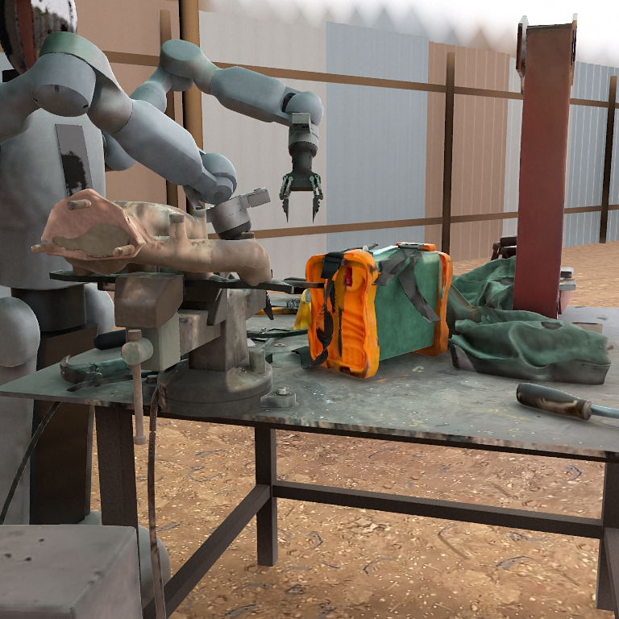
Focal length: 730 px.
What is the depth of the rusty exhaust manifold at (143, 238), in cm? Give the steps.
True size: about 25.9 cm
Endpoints: (42, 233), (260, 244)
Apparent size = sqrt((260 - 42)^2 + (244 - 233)^2) = 218 px
Distance from the camera = focal length * true size / apparent size = 730 * 25.9 / 218 = 86.7 cm
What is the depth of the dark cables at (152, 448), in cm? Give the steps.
True size: about 25.2 cm
Endpoints: (151, 551), (154, 391)
Apparent size = sqrt((154 - 151)^2 + (551 - 391)^2) = 160 px
Distance from the camera = focal length * true size / apparent size = 730 * 25.2 / 160 = 115.0 cm
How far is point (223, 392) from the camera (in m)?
1.076
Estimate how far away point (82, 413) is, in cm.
167.1
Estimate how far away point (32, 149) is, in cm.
140.8
